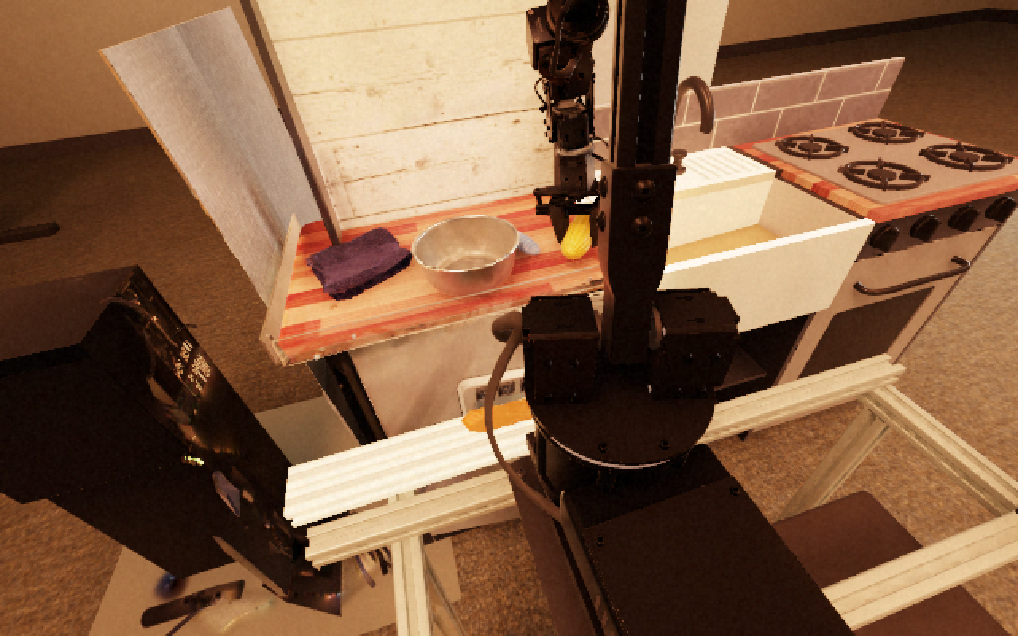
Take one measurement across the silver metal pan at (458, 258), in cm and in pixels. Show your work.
Physical size ≈ 10.4 cm
Opposite edges: (419, 265), (518, 243)
Size in the image = √((518 - 419)² + (265 - 243)²) = 101 px
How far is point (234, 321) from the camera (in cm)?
130.5
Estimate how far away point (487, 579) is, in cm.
71.6
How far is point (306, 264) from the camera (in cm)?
52.9
